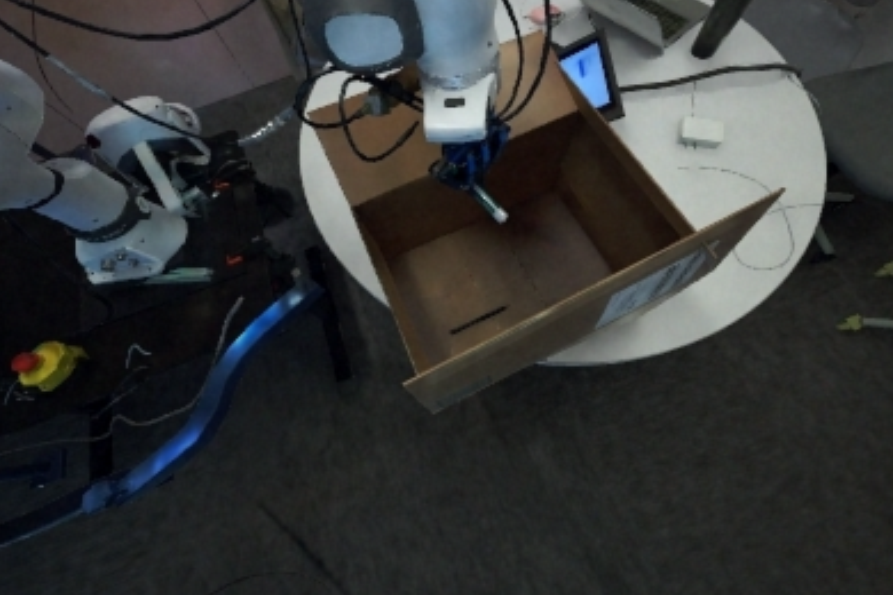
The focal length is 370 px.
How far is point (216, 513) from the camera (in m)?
1.334
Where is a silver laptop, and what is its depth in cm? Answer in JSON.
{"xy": [678, 14], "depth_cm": 109.0}
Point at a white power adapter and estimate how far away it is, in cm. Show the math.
Position in the image: (697, 129)
Opposite edges: (676, 132), (722, 132)
Apparent size = 722 − 676 = 46 px
Actual size ≈ 10.9 cm
Depth = focal length × actual size ÷ apparent size = 370 × 10.9 ÷ 46 = 87.7 cm
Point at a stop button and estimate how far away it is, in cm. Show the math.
Position in the image: (51, 365)
Opposite edges: (48, 343), (58, 388)
Apparent size = √((58 − 48)² + (388 − 343)²) = 46 px
Actual size ≈ 9.5 cm
Depth = focal length × actual size ÷ apparent size = 370 × 9.5 ÷ 46 = 76.4 cm
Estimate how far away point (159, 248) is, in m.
0.779
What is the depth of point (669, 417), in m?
1.337
